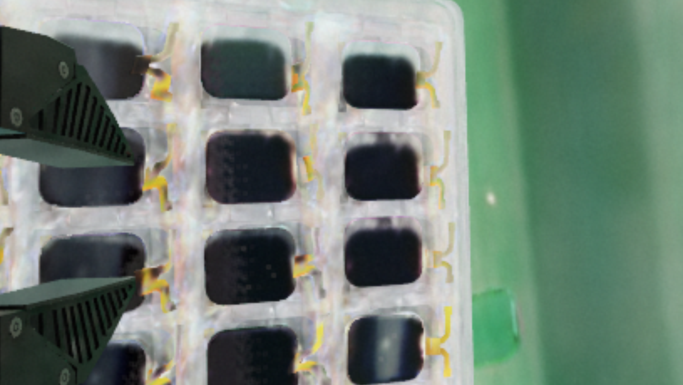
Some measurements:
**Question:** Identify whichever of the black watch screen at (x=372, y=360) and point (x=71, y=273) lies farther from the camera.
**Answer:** Probably the black watch screen at (x=372, y=360).

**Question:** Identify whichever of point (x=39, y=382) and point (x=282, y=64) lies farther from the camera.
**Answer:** Probably point (x=282, y=64).

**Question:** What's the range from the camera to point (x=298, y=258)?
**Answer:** I'd say 28.0 centimetres.

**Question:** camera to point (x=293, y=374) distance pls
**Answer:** 27.9 centimetres or so.

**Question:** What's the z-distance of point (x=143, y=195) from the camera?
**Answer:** It's 25.5 centimetres away.

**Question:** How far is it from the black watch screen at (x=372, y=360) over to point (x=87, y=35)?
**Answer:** 21.1 centimetres

